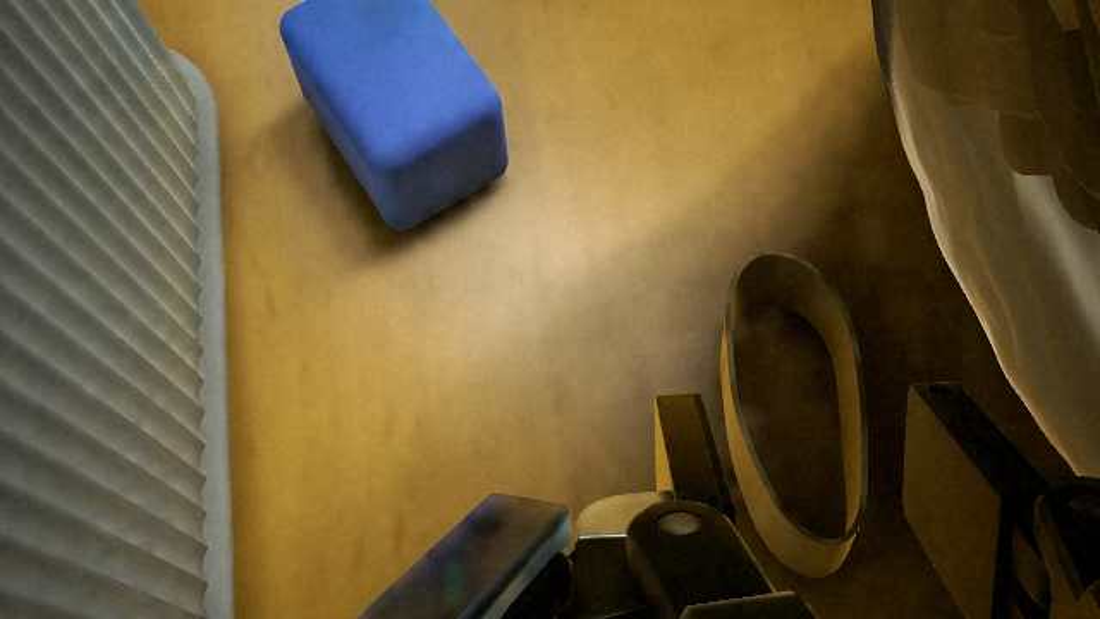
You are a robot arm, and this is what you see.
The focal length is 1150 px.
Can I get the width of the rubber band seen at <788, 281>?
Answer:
24 mm
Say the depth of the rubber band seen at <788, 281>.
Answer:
214 mm
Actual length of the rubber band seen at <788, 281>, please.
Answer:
59 mm
